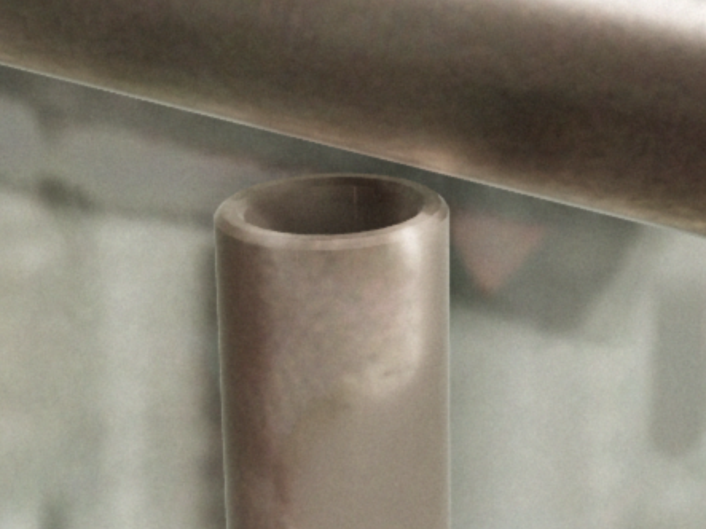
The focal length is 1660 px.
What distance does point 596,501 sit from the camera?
0.225 metres

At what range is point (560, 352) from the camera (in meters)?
0.218

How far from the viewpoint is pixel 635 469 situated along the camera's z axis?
0.223 metres

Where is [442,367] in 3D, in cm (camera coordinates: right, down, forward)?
(1.1, 1.2, 19.8)

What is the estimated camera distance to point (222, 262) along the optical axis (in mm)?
194

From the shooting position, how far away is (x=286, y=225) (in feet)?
0.680

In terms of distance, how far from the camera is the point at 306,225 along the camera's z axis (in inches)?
8.21

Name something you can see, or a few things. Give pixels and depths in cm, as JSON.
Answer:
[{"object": "metal socket", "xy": [305, 329], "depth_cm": 18.8}]

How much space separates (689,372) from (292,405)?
0.189 ft

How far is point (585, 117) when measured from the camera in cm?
17.2

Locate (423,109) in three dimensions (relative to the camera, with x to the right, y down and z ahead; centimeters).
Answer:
(0.7, -1.6, 17.5)

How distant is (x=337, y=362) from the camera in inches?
7.43

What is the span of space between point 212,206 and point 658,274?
5.8cm
